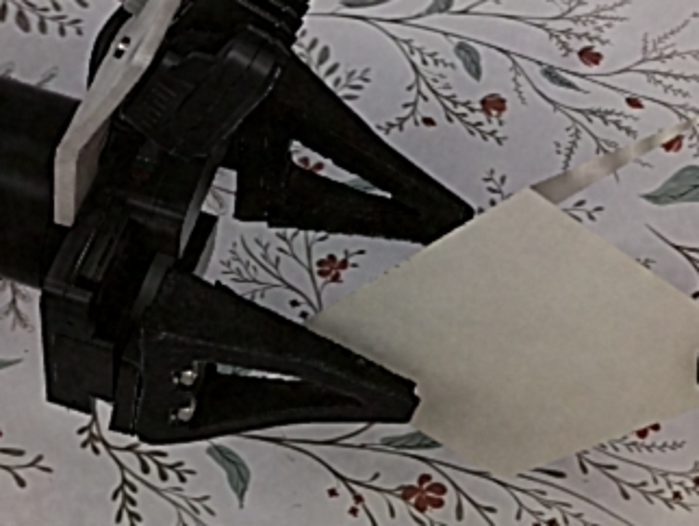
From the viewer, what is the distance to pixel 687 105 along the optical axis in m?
0.675

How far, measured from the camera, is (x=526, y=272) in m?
0.407

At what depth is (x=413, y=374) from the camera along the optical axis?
0.469 m

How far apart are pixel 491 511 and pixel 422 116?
18.5 centimetres

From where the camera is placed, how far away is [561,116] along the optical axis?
669 millimetres

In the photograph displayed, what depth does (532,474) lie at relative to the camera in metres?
0.577

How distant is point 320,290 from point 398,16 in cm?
15.0

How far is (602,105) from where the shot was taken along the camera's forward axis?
67.3 cm

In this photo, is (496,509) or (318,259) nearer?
(496,509)

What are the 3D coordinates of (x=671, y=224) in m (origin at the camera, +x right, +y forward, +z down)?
(0.135, 0.640, -0.016)

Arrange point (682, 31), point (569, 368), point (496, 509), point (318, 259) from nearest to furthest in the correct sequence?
point (569, 368), point (496, 509), point (318, 259), point (682, 31)

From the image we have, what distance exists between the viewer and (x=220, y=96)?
362mm

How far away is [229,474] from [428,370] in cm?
13.7

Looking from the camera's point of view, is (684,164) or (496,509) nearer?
(496,509)

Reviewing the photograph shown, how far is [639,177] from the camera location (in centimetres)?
65.3

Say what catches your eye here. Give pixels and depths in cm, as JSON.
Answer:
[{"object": "white letter", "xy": [485, 318], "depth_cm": 43.1}]

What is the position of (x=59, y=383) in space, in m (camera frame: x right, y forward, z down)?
(-0.081, 0.433, 0.034)

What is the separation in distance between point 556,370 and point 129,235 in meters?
0.127
